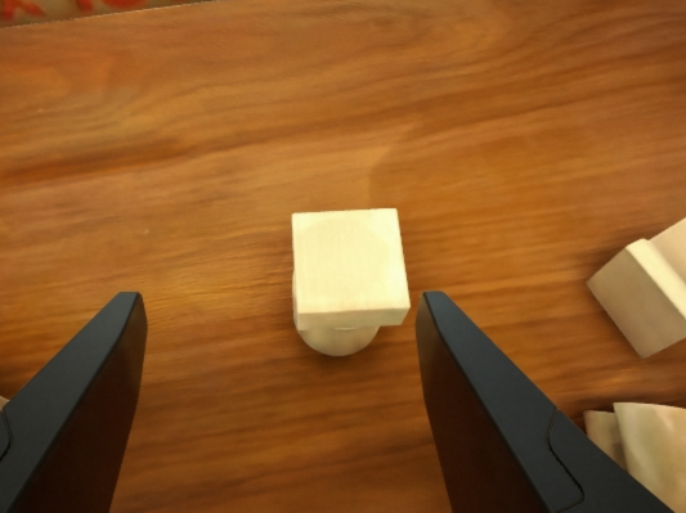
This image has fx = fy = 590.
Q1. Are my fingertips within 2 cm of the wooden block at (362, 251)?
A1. Nope.

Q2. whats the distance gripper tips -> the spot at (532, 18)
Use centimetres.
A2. 20.3

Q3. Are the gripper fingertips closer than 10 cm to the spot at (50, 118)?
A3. Nope.

